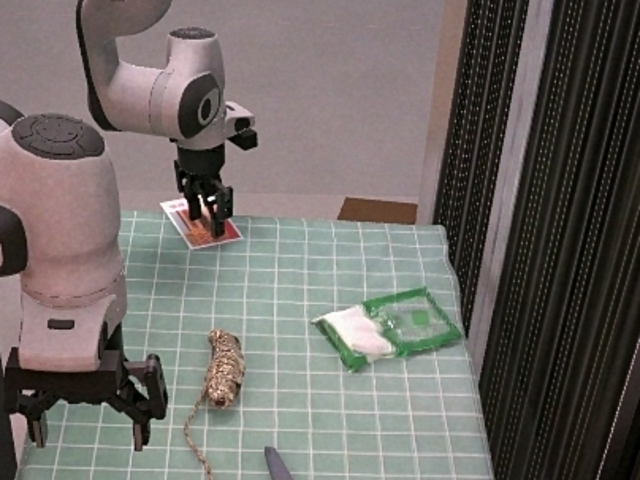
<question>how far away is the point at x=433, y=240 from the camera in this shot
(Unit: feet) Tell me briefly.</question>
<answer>Somewhere near 6.3 ft.</answer>
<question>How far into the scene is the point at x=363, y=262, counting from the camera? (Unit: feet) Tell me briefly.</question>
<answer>6.1 ft.</answer>
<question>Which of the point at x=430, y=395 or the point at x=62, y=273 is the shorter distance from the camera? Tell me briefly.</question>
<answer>The nearer one is the point at x=62, y=273.</answer>
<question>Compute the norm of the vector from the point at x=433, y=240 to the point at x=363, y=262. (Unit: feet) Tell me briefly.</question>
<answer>Best guess: 0.4 ft.</answer>
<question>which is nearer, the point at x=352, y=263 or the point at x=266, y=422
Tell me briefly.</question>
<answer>The point at x=266, y=422 sits closer.</answer>
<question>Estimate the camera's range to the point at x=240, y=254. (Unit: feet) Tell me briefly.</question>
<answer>Estimated at 6.1 ft.</answer>
